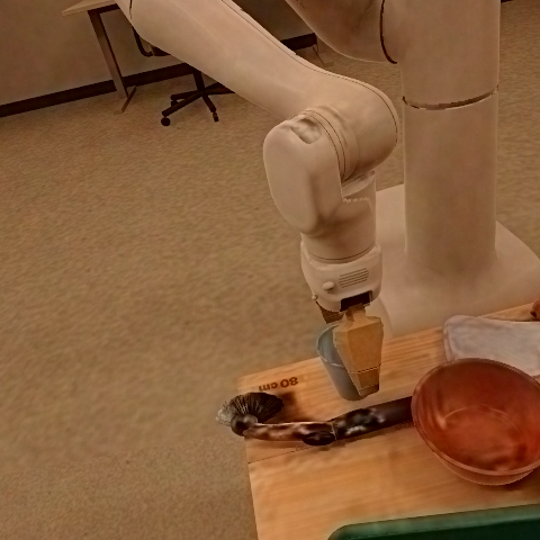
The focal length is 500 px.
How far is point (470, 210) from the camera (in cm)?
89.9
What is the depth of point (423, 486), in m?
0.542
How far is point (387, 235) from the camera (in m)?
1.205
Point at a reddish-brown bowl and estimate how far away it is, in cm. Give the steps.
Pixel: (503, 426)
Edges: (442, 363), (530, 471)
Size in the image = sqrt((530 - 442)**2 + (471 - 363)**2) = 139 px
Actual size ~ 15.0 cm
Distance = focal length * actual size / size in the image = 500 * 15.0 / 139 = 54.0 cm
